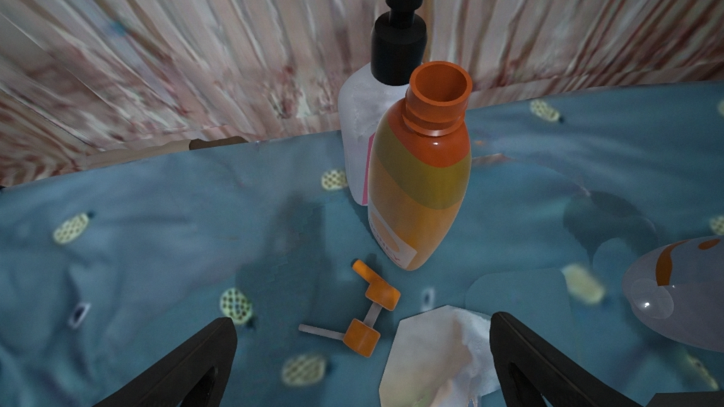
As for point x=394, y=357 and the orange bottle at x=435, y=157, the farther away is point x=394, y=357.
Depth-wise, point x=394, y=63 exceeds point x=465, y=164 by 3.3 cm.
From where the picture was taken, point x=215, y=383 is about 8.4 cm away.
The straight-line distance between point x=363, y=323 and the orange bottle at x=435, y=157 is 19.8 cm.
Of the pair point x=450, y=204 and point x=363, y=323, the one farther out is point x=363, y=323.
